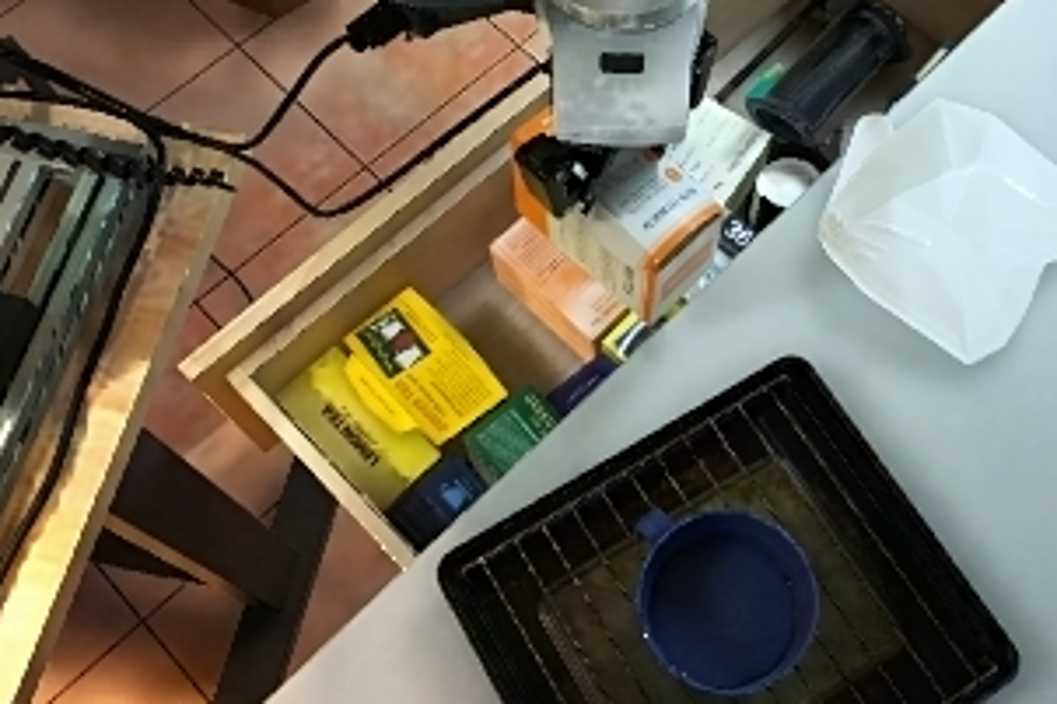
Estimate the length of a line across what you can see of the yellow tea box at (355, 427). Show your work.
Actual size: about 13.8 cm
Edges: (301, 371), (412, 486)
Size in pixels = sqrt((412 - 301)^2 + (486 - 371)^2) = 160 px
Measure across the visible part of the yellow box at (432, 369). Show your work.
Actual size: about 9.4 cm
Edges: (383, 419), (463, 340)
Size in pixels = sqrt((463 - 383)^2 + (419 - 340)^2) = 112 px
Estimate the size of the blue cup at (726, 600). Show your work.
Actual size: about 11.3 cm
Edges: (726, 508), (726, 692)
Size in pixels = 692 - 508 = 184 px
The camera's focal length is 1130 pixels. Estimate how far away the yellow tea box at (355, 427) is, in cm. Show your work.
Depth = focal length * actual size / size in pixels = 1130 * 13.8 / 160 = 97.5 cm
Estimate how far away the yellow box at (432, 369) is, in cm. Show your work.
Depth = focal length * actual size / size in pixels = 1130 * 9.4 / 112 = 94.8 cm
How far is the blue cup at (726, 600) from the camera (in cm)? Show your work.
Depth = focal length * actual size / size in pixels = 1130 * 11.3 / 184 = 69.4 cm
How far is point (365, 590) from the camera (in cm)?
166.9
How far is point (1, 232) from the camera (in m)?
0.981
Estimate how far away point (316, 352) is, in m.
0.943
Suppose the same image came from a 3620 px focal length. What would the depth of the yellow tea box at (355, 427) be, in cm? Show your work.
Depth = focal length * actual size / size in pixels = 3620 * 13.8 / 160 = 312.2 cm
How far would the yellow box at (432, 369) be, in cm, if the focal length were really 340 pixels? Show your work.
Depth = focal length * actual size / size in pixels = 340 * 9.4 / 112 = 28.5 cm
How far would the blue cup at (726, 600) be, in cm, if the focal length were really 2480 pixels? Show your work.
Depth = focal length * actual size / size in pixels = 2480 * 11.3 / 184 = 152.3 cm
